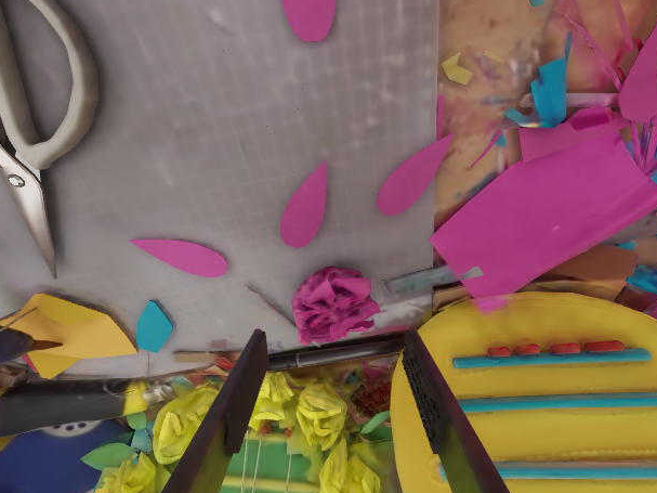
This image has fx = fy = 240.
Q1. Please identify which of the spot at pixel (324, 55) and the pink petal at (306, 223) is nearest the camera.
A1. The spot at pixel (324, 55)

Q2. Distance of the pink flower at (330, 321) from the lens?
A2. 171mm

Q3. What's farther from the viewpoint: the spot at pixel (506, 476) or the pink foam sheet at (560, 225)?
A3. The pink foam sheet at (560, 225)

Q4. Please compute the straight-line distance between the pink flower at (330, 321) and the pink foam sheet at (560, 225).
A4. 182mm

